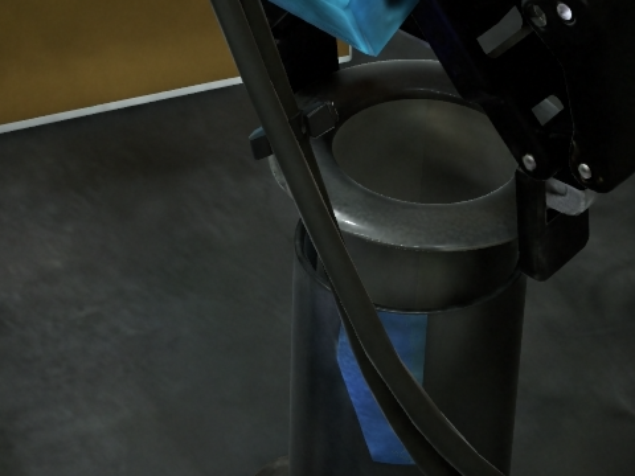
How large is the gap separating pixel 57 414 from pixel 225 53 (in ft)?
0.628

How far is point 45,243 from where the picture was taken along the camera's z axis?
42.71 inches

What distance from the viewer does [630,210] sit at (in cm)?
110.9

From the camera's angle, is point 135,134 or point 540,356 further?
point 135,134

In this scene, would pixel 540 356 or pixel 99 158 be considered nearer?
pixel 540 356

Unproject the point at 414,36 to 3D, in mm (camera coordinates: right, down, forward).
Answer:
(24, -50, 811)

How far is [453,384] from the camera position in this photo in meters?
0.866

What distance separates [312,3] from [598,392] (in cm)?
38.1

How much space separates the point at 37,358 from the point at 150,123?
0.445 feet

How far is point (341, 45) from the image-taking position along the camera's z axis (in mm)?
1170

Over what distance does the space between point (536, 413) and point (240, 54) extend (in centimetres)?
44.2

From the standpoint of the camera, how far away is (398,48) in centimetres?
118.5

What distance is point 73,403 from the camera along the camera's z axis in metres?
1.019

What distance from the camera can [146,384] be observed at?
40.47 inches

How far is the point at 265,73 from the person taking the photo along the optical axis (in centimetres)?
59.9

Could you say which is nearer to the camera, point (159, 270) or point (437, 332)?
point (437, 332)

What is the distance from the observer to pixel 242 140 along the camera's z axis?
1.135 metres

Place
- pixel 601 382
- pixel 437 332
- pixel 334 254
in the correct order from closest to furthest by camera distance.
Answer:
1. pixel 334 254
2. pixel 437 332
3. pixel 601 382

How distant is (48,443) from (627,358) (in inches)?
7.46

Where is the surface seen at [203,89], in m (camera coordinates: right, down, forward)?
(-0.041, -0.053, 1.158)

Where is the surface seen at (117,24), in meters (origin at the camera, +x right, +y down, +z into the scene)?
(-0.070, -0.074, 1.129)

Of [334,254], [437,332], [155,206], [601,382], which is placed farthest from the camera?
[155,206]

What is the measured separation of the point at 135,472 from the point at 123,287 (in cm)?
9.2
